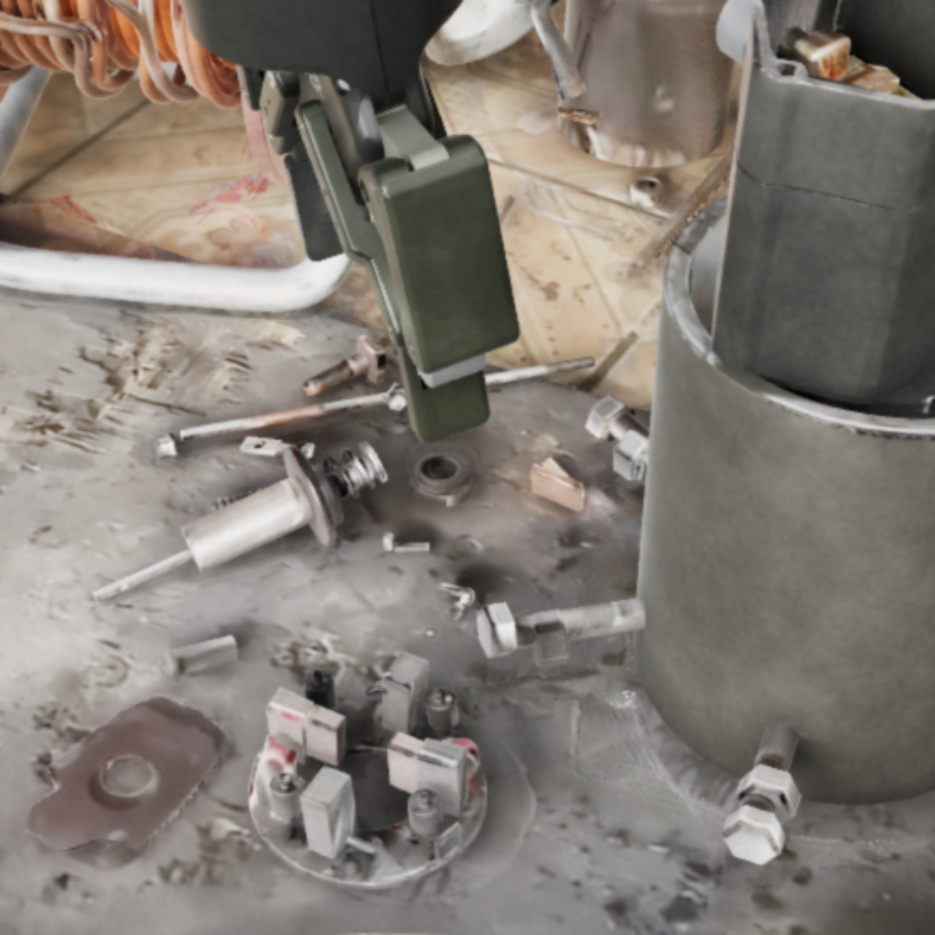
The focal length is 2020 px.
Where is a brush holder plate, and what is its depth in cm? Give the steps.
Pixel: (300, 745)
Endpoints: (249, 801), (478, 752)
Size in the image = √((478 - 249)² + (801 - 752)²) = 234 px
True size ≈ 7.5 cm
Distance = focal length × true size / size in the image = 2020 × 7.5 / 234 = 64.7 cm
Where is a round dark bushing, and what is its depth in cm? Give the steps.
Pixel: (454, 496)
Endpoints: (411, 479), (476, 479)
Size in the image = 476 - 411 = 65 px
True size ≈ 2.5 cm
Distance = focal length × true size / size in the image = 2020 × 2.5 / 65 = 77.7 cm
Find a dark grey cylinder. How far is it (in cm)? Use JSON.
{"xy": [858, 550], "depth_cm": 59.8}
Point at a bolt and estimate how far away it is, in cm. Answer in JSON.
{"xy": [371, 364], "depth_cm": 83.0}
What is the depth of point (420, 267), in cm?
49.0
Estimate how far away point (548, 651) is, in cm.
67.9
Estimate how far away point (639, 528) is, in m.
0.771
